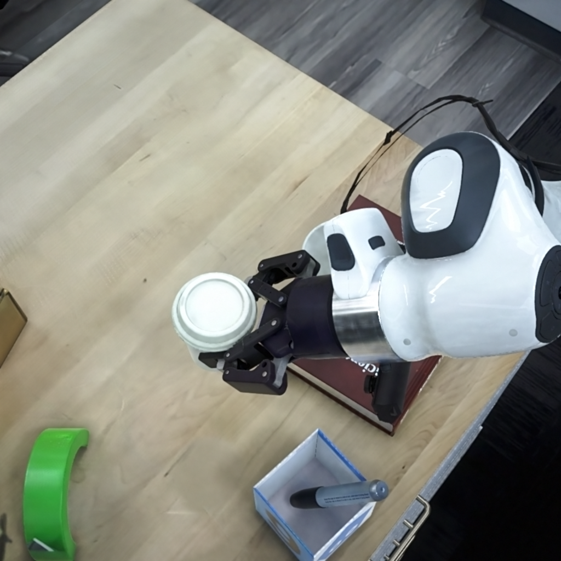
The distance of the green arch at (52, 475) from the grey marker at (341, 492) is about 298 millimeters.
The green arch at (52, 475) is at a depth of 826 millimeters.
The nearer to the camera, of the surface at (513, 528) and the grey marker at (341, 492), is the grey marker at (341, 492).
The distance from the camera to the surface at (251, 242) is 1038 millimeters.
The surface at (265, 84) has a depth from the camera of 1166 millimeters.
